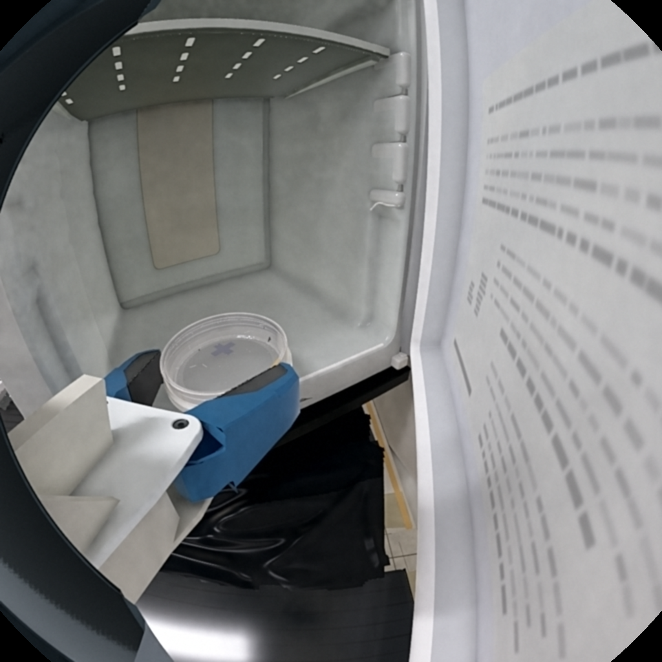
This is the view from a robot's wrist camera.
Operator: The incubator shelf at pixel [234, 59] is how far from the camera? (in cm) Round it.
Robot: About 16 cm.
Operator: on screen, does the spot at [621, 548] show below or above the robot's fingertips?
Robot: In the photo, the spot at [621, 548] is below the robot's fingertips.
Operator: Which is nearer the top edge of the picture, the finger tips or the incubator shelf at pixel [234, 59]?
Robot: The incubator shelf at pixel [234, 59] is closer to the top edge than the finger tips.
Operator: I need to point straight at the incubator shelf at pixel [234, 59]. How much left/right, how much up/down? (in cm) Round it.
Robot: I'd say 1 cm left and 23 cm up.
